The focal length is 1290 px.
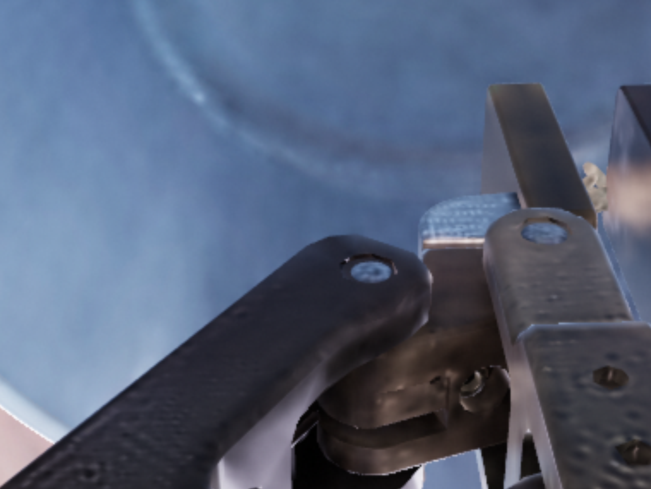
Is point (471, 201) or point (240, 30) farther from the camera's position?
point (240, 30)

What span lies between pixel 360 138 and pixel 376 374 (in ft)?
0.402

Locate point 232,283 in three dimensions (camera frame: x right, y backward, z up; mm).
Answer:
(-16, -225, -7)

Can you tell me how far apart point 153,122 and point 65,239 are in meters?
0.028

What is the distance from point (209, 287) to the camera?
22.2cm

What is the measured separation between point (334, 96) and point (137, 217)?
4.4 cm

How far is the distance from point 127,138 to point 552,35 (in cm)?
7.6

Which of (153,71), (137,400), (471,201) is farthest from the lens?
(153,71)

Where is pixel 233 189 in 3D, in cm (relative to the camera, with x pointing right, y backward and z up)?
(-1.6, -22.9, 1.0)

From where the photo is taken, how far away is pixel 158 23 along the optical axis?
21.5cm

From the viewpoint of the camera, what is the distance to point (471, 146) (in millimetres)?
244

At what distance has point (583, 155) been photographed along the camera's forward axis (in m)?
0.244

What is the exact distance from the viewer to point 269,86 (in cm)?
23.1

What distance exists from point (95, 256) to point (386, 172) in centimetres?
6.4

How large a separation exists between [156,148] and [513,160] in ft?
0.280

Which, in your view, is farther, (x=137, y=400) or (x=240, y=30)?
(x=240, y=30)

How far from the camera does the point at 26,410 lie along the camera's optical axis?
19.1 cm

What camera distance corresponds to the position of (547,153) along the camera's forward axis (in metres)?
0.149

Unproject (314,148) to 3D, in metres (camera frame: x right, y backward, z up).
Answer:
(-0.002, -0.239, 0.018)

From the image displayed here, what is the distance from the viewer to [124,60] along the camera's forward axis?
0.689ft

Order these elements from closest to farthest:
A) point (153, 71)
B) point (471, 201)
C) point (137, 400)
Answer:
point (137, 400) < point (471, 201) < point (153, 71)

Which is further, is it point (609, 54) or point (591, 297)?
point (609, 54)

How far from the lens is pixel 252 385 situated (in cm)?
10.8
